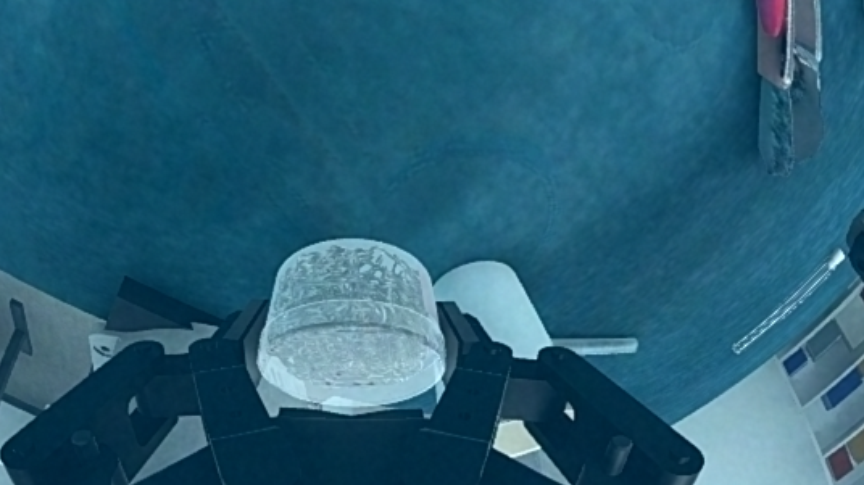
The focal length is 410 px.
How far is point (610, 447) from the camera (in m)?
0.062
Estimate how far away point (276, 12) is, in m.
0.126
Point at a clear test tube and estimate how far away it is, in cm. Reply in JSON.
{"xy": [798, 297], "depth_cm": 31.9}
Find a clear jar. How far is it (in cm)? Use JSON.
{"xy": [308, 281], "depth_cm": 12.1}
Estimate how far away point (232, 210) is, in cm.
18.2
